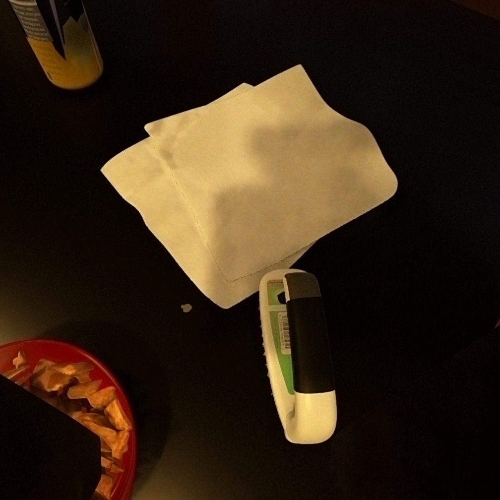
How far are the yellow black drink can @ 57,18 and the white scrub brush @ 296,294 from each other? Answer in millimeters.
286 millimeters
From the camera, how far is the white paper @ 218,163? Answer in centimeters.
28.1 centimeters
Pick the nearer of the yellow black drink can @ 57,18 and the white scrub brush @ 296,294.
the white scrub brush
